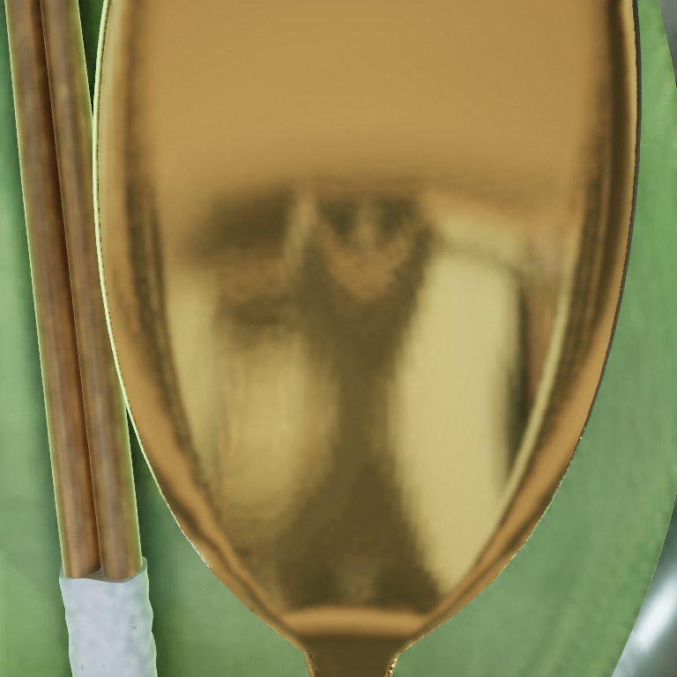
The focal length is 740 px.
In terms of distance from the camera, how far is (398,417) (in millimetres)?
64

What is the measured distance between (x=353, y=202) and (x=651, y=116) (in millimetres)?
60

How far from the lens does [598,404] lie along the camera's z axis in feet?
0.40

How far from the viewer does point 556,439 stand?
0.06m

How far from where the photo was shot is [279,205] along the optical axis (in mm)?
61

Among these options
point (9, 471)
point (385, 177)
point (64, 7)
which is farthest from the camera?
point (9, 471)

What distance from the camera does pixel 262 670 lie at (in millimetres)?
146

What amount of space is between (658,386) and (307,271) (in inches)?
3.11

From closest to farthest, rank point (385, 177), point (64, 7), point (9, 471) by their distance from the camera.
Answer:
1. point (385, 177)
2. point (64, 7)
3. point (9, 471)

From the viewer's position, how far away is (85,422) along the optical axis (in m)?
0.11

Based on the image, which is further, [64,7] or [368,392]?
[64,7]

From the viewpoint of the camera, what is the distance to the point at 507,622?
0.14m

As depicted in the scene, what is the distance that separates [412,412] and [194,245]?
23 millimetres

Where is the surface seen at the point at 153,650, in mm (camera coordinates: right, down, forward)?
(-32, 54, 127)

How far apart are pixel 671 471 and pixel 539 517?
7.5 cm

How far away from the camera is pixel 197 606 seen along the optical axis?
0.14 metres

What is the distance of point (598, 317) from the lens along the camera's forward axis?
57mm

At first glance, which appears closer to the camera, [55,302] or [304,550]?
[304,550]

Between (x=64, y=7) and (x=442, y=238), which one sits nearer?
(x=442, y=238)

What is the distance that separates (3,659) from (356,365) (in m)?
0.12

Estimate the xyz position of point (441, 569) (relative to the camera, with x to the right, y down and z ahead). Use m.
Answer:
(0.009, 0.019, 0.061)

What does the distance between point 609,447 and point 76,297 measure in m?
0.09

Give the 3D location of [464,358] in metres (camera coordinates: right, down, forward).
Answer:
(0.011, 0.002, 0.062)
